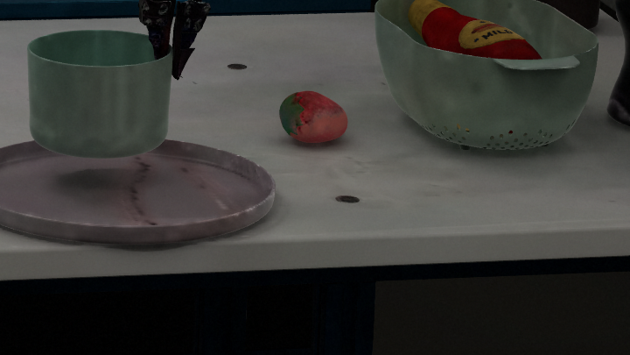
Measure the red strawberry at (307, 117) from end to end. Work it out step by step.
Physical span: about 6.2 cm
Endpoints: (280, 117), (347, 117)
Apparent span = 347 - 280 = 67 px
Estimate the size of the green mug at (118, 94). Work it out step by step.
Physical span: about 12.2 cm
Endpoints: (29, 94), (170, 94)
Apparent span = 170 - 29 = 141 px
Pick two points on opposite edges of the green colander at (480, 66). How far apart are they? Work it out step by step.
Physical span: about 20.9 cm
Endpoints: (381, 66), (596, 66)
Apparent span = 596 - 381 = 215 px
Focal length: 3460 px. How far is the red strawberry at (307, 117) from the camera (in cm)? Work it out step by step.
Distance from the camera = focal length * physical span / apparent span = 3460 * 6.2 / 67 = 320.2 cm
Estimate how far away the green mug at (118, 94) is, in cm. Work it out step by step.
Distance from the camera = focal length * physical span / apparent span = 3460 * 12.2 / 141 = 299.4 cm
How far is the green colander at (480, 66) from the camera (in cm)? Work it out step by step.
Distance from the camera = focal length * physical span / apparent span = 3460 * 20.9 / 215 = 336.3 cm
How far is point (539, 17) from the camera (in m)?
3.299
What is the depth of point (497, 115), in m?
3.108
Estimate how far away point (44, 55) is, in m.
3.021
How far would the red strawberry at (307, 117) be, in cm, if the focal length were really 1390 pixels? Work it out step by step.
Distance from the camera = focal length * physical span / apparent span = 1390 * 6.2 / 67 = 128.6 cm
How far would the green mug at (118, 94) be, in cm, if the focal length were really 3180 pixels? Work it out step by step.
Distance from the camera = focal length * physical span / apparent span = 3180 * 12.2 / 141 = 275.1 cm
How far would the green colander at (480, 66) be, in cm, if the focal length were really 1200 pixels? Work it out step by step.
Distance from the camera = focal length * physical span / apparent span = 1200 * 20.9 / 215 = 116.7 cm
